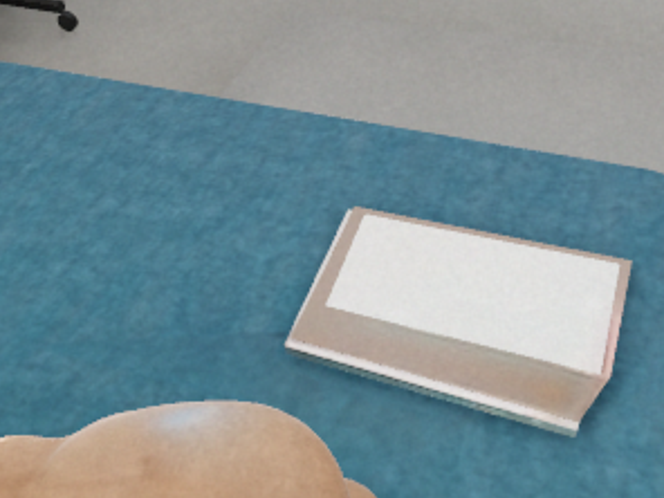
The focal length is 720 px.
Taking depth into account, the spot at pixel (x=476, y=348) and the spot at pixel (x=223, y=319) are 171 millimeters apart.
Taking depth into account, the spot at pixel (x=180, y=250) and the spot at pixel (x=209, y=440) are 267 millimeters apart.
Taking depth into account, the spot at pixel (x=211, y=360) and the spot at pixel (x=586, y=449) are 235 millimeters apart.
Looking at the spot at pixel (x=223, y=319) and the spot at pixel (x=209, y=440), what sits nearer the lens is the spot at pixel (x=209, y=440).
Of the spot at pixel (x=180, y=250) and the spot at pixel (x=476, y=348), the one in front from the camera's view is the spot at pixel (x=476, y=348).
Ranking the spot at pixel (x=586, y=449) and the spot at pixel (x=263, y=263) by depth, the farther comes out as the spot at pixel (x=263, y=263).
